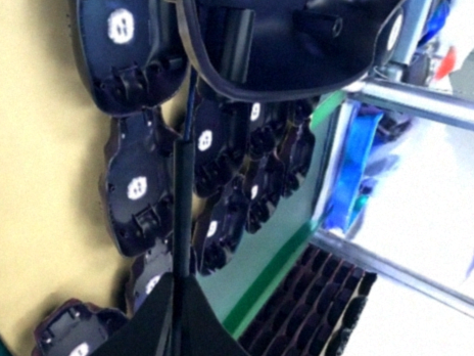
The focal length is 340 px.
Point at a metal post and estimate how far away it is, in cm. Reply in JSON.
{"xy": [469, 109], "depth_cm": 58.2}
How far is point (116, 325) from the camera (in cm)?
33.0
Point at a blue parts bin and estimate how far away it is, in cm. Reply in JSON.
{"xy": [345, 216], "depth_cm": 96.4}
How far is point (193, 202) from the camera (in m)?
0.386
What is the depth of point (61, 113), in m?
0.224
